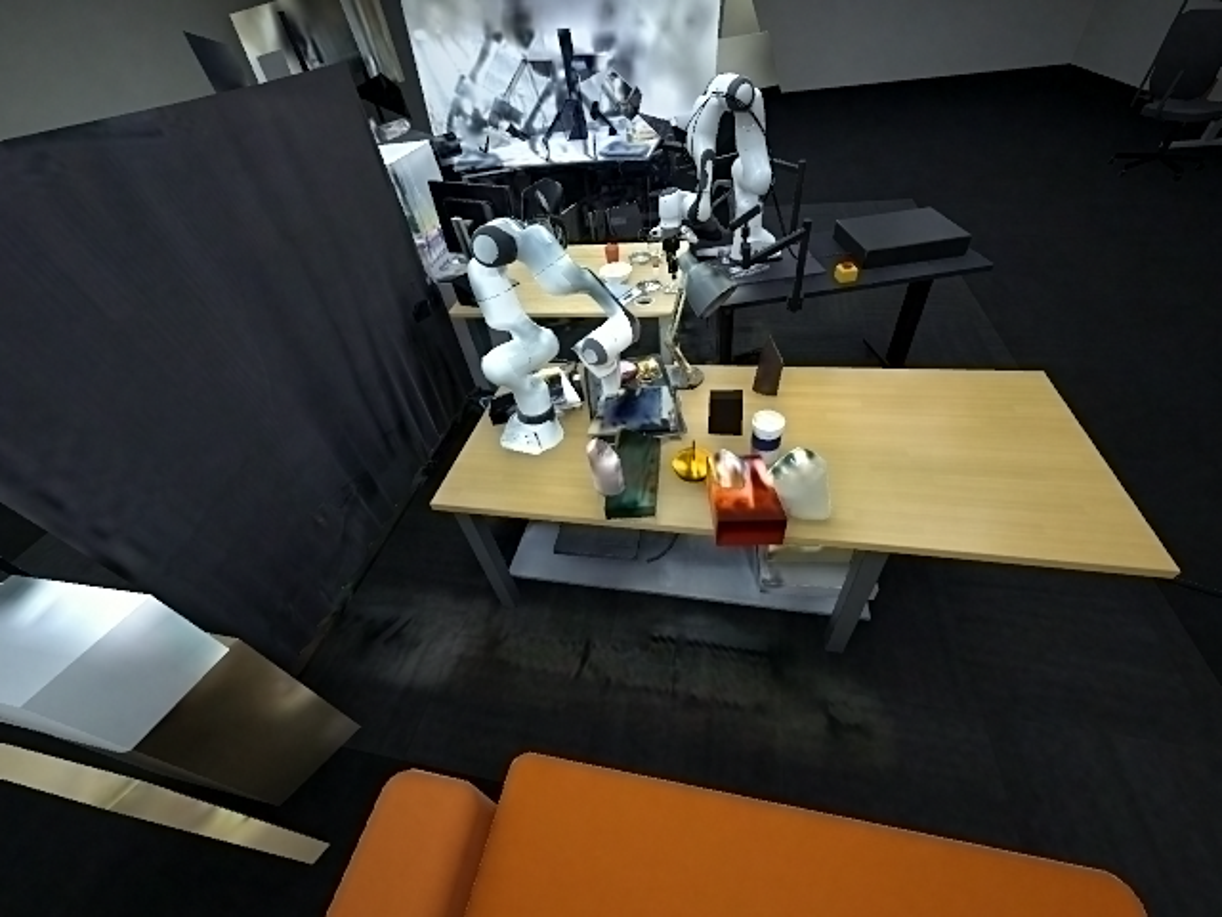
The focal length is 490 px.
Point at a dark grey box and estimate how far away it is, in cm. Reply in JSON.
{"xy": [894, 232], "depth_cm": 223.0}
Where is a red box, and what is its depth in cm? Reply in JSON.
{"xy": [745, 499], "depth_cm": 130.7}
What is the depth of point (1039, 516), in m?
1.293
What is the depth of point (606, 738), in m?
1.638
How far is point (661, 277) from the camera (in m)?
2.361
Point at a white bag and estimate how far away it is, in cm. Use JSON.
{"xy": [797, 476], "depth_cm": 127.0}
